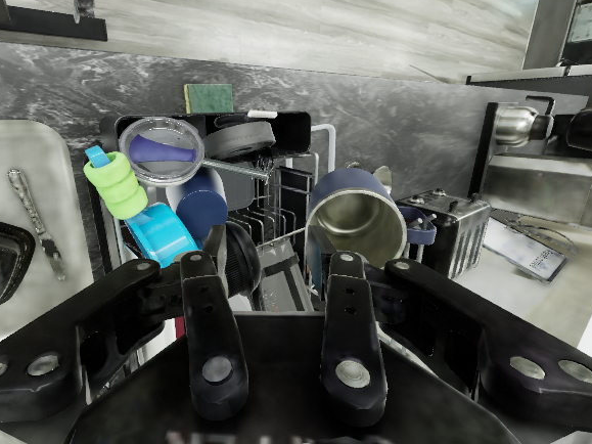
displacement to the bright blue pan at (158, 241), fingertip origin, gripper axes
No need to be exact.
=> 0.10 m to the left, 0.05 m down and 0.11 m forward.
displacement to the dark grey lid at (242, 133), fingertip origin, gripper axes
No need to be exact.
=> 0.02 m to the left, 0.05 m up and 0.16 m forward.
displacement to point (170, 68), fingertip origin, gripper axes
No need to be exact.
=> 0.13 m to the left, 0.14 m up and 0.33 m forward.
